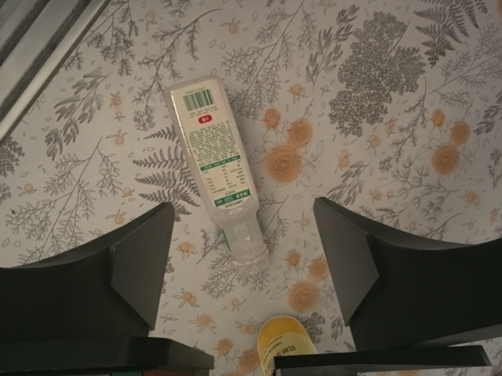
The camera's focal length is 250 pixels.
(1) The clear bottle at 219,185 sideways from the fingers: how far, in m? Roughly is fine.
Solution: 0.02 metres to the left, more or less.
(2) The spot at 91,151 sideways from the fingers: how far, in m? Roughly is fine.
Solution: 0.17 metres to the left, more or less.
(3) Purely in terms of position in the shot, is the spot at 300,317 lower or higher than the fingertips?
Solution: The spot at 300,317 is lower in the shot.
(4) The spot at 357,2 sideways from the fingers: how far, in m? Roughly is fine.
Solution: 0.14 metres to the right, more or less.
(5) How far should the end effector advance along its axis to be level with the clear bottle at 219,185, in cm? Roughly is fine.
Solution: Approximately 7 centimetres.
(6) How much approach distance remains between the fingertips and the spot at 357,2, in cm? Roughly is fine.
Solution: About 27 centimetres, forward only.
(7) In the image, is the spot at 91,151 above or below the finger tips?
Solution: The spot at 91,151 appears above the finger tips in the image.
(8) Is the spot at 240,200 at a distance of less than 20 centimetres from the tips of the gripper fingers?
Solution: yep
